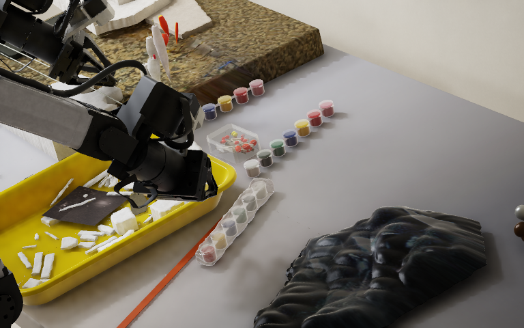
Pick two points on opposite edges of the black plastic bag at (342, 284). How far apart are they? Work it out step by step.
Actual span: about 34.0 cm
Opposite edges: (253, 325), (479, 223)
Span in pixels = sqrt((479 - 253)^2 + (325 - 223)^2) = 248 px
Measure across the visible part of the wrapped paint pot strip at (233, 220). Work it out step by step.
Actual span: about 3.6 cm
Opposite edges: (225, 214), (244, 229)
Span in pixels = sqrt((244 - 225)^2 + (229 - 214)^2) = 24 px
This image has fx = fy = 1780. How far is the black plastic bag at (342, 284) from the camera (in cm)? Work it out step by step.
Distance = focal length * actual span / span in pixels = 1780 * 34.0 / 248 = 244.0 cm
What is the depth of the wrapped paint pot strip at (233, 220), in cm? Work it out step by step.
Distance = focal length * actual span / span in pixels = 1780 * 3.6 / 24 = 267.0 cm
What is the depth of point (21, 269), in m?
2.589
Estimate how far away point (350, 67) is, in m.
2.933
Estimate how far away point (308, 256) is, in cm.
242.8
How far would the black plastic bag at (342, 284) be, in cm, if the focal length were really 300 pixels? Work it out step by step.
Distance = focal length * actual span / span in pixels = 300 * 34.0 / 248 = 41.1 cm
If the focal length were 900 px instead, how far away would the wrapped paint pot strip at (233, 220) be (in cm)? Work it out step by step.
Distance = focal length * actual span / span in pixels = 900 * 3.6 / 24 = 135.0 cm
